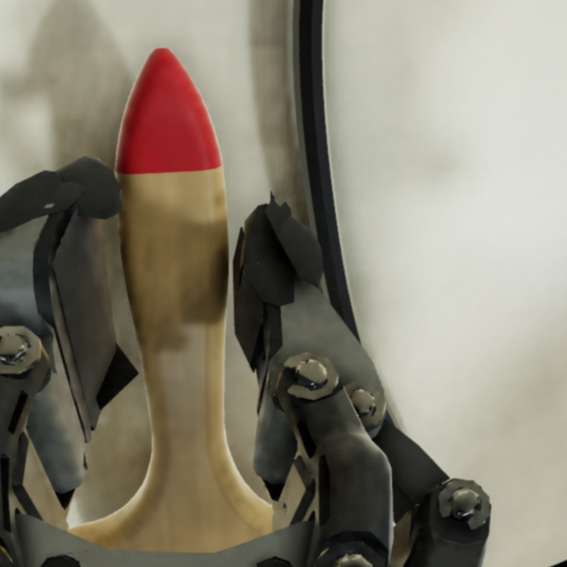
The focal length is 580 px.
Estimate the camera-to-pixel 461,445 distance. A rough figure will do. 21 cm.
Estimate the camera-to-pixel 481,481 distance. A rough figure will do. 22 cm.
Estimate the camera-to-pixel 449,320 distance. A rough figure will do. 18 cm.
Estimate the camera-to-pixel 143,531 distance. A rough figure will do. 16 cm.
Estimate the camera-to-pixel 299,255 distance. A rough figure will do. 11 cm.
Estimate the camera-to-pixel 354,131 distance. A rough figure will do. 15 cm.
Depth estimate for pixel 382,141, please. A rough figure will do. 15 cm.
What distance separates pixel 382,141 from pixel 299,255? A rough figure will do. 6 cm.
